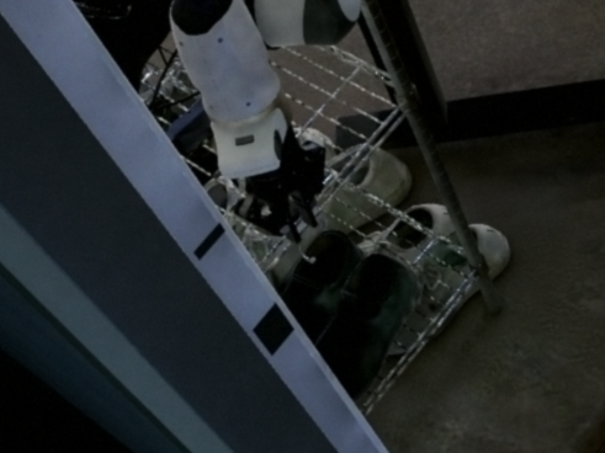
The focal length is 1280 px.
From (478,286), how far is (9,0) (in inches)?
57.65

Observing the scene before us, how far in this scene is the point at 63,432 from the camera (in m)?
2.308

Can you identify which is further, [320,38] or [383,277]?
[383,277]

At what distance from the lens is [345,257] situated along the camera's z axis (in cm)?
202.6

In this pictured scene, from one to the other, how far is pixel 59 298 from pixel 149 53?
1001 millimetres

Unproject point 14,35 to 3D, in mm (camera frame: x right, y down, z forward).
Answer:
(-163, -108, 740)

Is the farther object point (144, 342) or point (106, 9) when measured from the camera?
point (106, 9)

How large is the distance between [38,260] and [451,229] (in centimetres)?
139.1

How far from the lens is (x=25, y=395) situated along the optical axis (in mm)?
2381

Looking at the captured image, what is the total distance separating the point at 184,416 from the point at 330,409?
0.220m

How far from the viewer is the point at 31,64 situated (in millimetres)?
758

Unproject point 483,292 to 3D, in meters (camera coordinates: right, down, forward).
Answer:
(0.291, 0.106, 2.041)

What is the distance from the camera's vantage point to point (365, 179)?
7.330ft

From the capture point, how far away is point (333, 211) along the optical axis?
2.235 m

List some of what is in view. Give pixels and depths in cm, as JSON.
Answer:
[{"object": "wire shoe rack", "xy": [476, 259], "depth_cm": 195.8}, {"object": "dark shoe", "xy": [375, 289], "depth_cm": 197.7}]

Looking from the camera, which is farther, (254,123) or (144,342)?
(254,123)

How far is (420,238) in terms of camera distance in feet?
7.195

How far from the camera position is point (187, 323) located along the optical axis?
3.166ft
